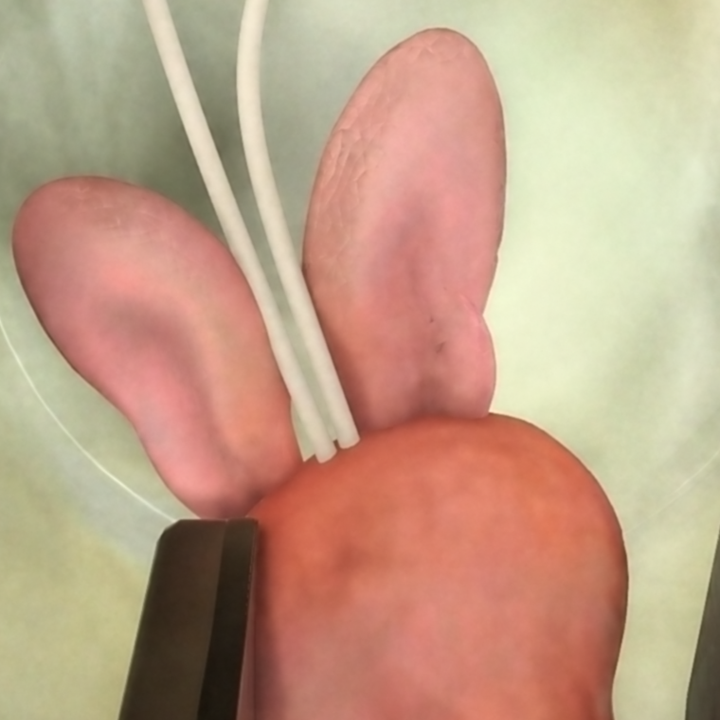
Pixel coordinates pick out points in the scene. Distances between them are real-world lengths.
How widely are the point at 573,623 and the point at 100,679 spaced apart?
0.282 feet

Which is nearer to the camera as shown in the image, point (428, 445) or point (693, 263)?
point (428, 445)

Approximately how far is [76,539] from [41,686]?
0.94 inches

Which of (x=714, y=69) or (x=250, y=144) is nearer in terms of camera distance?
(x=250, y=144)

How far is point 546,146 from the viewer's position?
0.141m

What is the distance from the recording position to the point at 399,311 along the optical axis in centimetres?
7.9

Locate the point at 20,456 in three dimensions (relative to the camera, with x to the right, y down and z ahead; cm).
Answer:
(-4.5, 1.3, 15.5)

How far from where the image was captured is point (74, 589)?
0.151 meters

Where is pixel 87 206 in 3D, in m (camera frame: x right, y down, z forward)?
(-0.017, -0.009, 0.073)

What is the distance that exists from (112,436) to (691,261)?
80mm

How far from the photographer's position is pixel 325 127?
0.458 ft

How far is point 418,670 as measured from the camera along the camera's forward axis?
71 mm

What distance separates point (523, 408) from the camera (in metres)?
0.161

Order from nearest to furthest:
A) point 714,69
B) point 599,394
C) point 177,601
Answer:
1. point 177,601
2. point 714,69
3. point 599,394

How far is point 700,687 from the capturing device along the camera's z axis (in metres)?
0.084

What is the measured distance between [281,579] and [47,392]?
9.2 centimetres

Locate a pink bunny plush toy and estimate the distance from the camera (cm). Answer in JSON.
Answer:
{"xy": [413, 656], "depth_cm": 7.1}

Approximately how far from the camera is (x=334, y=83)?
0.137 metres
